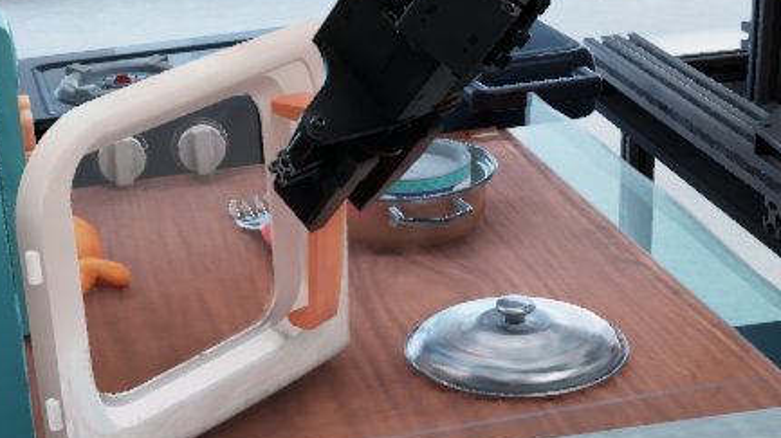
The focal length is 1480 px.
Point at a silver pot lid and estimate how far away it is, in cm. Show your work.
Pixel: (509, 346)
Endpoints: (404, 346), (629, 346)
Span in the image = 629 - 404 = 225 px
Physical span ≈ 9.5 cm
Distance from the camera = focal length · physical span / span in the image = 1480 · 9.5 / 225 = 62.5 cm
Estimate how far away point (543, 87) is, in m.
0.903
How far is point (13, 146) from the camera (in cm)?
65.9
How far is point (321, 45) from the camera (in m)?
0.542
